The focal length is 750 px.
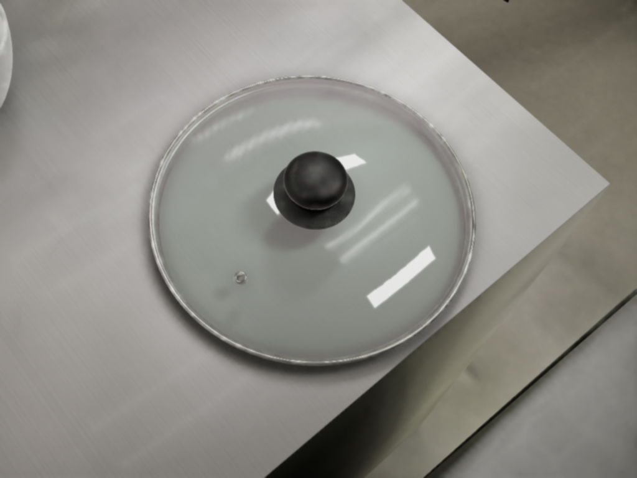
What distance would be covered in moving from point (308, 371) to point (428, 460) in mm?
957

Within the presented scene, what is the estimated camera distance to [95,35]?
2.121ft

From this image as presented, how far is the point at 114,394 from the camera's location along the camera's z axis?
0.510 m

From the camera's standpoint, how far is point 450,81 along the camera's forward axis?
644 mm

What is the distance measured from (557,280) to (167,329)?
121.2 centimetres

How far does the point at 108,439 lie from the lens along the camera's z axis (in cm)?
49.7

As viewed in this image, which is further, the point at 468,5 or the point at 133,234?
the point at 468,5

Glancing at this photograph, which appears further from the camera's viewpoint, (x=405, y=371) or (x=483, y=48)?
(x=483, y=48)

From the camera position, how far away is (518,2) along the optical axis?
1.924 m

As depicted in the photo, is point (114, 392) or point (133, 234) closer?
point (114, 392)

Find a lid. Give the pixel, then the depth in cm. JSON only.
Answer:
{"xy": [304, 205], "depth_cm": 52.3}

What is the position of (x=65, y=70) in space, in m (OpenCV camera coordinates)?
(-0.212, -0.141, 0.628)

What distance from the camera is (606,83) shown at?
182.2 centimetres

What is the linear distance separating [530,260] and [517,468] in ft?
1.828

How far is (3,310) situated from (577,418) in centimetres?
52.2

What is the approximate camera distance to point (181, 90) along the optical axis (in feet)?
2.052

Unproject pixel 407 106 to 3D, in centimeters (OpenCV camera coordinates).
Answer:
(7.3, -10.8, 61.3)

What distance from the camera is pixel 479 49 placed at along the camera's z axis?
1849mm
